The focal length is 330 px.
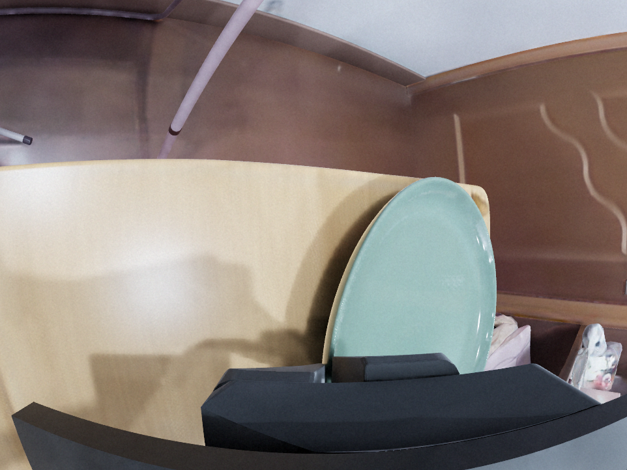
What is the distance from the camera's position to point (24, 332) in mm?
74

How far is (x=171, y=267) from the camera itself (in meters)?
0.11

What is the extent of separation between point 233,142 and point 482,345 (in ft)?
2.57

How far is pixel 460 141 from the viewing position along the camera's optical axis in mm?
1179

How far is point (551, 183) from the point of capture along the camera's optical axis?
907 mm

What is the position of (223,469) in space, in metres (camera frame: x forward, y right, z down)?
(0.031, -0.011, 0.027)

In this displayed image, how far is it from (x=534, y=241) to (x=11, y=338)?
1.24 meters

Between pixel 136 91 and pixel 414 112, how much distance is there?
1110 mm

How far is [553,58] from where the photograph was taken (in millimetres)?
813

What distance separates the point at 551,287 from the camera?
3.020 ft

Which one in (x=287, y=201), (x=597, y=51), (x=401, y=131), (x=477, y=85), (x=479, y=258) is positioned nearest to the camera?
(x=287, y=201)

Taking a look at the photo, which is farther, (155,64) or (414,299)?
(155,64)

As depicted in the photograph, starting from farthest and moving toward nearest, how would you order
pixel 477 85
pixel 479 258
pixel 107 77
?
pixel 477 85 → pixel 107 77 → pixel 479 258

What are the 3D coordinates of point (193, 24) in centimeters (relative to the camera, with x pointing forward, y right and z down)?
(74.9, -33.4, -58.4)

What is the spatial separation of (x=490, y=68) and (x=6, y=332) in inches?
54.07

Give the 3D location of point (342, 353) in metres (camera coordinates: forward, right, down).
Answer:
(0.140, 0.013, 0.052)

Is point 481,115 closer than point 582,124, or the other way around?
point 582,124

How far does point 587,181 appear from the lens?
803mm

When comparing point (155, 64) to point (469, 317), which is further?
point (155, 64)

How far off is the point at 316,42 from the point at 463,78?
59.7 centimetres

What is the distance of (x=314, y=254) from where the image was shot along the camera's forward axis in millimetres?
145

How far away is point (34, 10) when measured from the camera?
1.516 ft

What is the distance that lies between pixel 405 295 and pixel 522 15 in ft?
3.34
